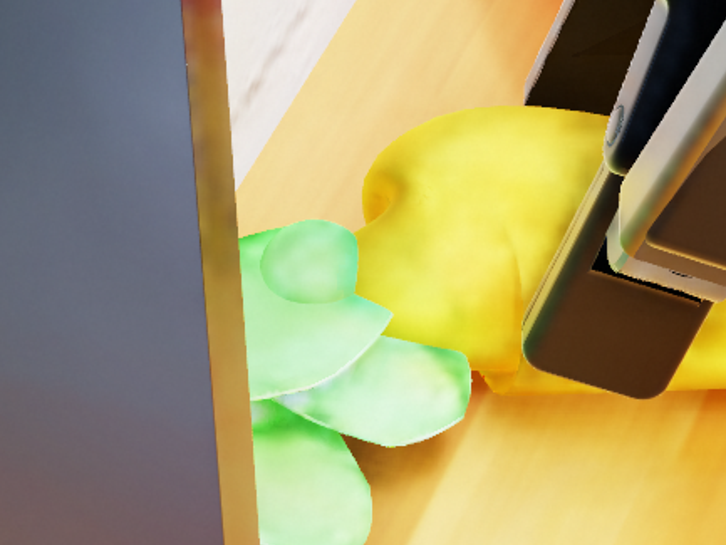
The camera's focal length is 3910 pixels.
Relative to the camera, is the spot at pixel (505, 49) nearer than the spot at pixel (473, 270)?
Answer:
No.
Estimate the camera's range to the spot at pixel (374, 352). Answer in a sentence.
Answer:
Looking through the camera, the spot at pixel (374, 352) is about 55.2 centimetres away.
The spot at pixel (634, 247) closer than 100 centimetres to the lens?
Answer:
Yes.
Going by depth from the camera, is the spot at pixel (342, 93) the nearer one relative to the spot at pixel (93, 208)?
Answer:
No.
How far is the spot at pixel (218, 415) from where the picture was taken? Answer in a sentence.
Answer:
The estimated depth of the spot at pixel (218, 415) from the camera is 47.8 centimetres.
